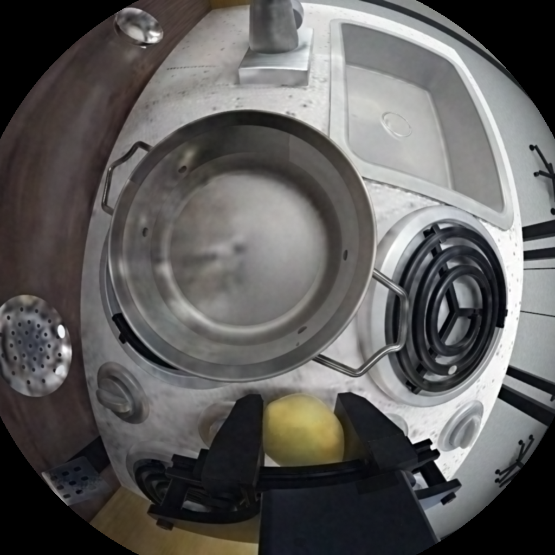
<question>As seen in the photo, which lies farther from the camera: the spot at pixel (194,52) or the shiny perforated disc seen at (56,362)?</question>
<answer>The farther one is the spot at pixel (194,52).</answer>
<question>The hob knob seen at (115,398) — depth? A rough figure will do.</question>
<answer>Close to 10 cm.</answer>
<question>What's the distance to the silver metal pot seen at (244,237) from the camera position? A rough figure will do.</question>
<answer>The silver metal pot seen at (244,237) sits about 9 cm away.</answer>
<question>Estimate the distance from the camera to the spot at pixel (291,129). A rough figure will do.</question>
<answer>That's 6 cm.</answer>
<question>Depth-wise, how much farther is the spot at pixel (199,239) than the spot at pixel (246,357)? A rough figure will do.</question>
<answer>About 2 cm further away.</answer>
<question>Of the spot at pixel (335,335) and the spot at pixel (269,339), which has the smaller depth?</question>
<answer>The closer one is the spot at pixel (335,335).</answer>
